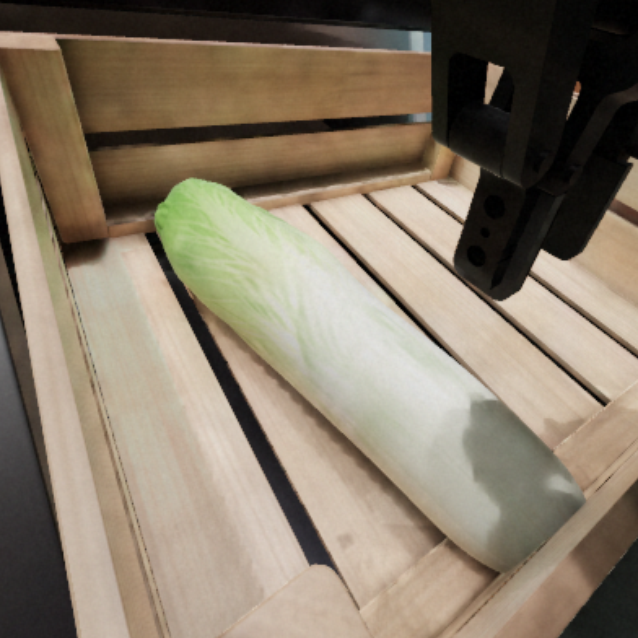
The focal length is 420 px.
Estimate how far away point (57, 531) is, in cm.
12.9
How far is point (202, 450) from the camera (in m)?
0.224
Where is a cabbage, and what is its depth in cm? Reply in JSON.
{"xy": [324, 339], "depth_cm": 20.7}
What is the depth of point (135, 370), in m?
0.254
